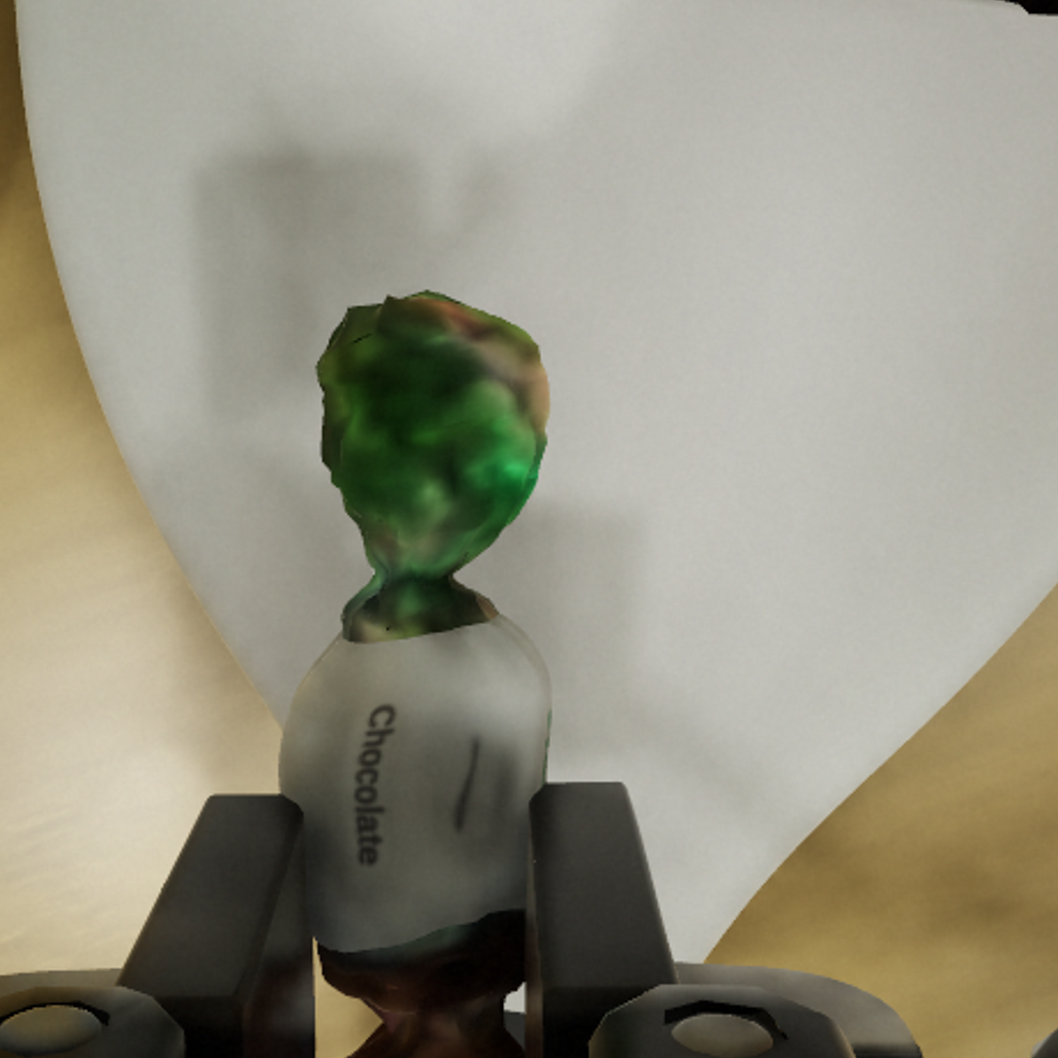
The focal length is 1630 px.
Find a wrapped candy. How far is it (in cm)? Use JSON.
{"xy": [438, 675], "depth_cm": 11.1}
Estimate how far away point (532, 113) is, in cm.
17.6
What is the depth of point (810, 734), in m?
0.192
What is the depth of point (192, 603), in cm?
21.6
